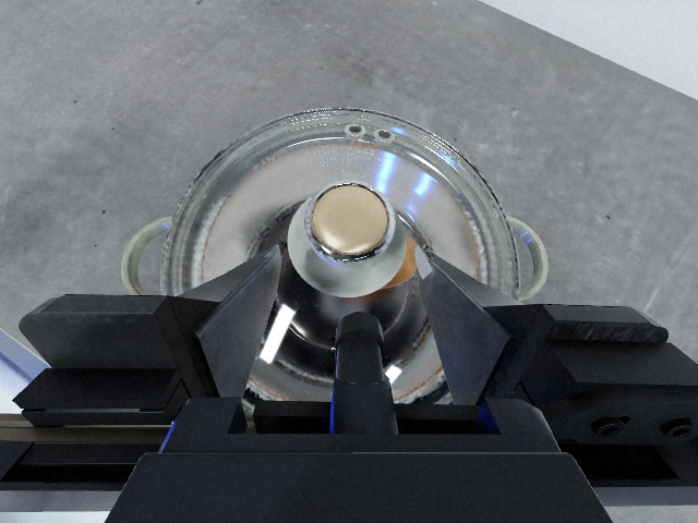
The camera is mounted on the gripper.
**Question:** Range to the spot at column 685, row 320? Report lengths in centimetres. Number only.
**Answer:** 32

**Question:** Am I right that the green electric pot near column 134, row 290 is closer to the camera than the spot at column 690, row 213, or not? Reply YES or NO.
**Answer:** YES

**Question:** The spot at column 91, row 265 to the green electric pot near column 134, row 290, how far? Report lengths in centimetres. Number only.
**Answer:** 19

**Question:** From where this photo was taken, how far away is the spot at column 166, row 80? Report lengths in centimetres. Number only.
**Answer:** 40

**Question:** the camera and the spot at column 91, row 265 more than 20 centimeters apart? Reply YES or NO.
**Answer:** YES

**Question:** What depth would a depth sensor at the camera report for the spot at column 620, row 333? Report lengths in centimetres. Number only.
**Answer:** 6

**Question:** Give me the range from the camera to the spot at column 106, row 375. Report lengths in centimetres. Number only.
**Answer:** 6

